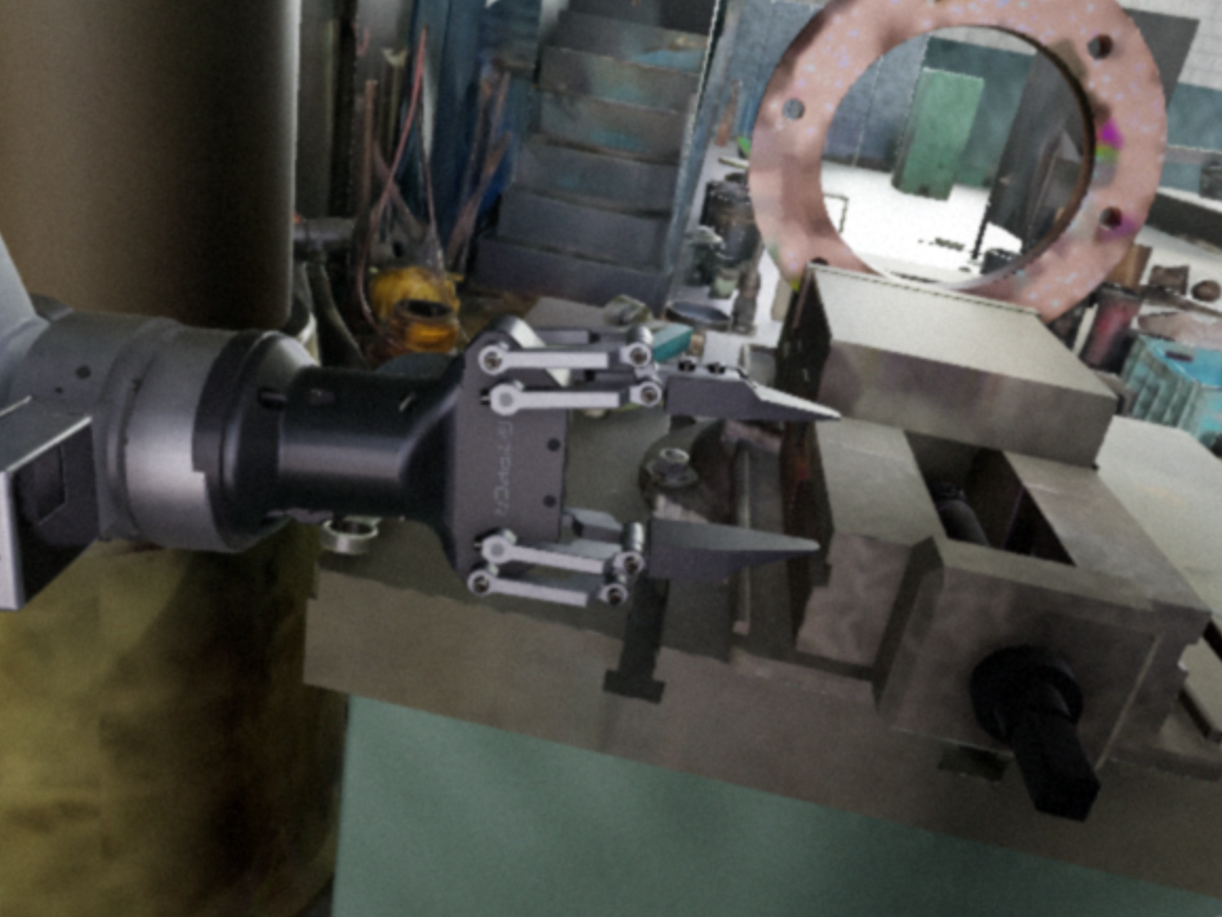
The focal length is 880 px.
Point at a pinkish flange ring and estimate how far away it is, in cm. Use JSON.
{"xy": [854, 24], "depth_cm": 57.1}
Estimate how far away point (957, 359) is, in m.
0.468
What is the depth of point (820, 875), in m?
0.506
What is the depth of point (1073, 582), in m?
0.333
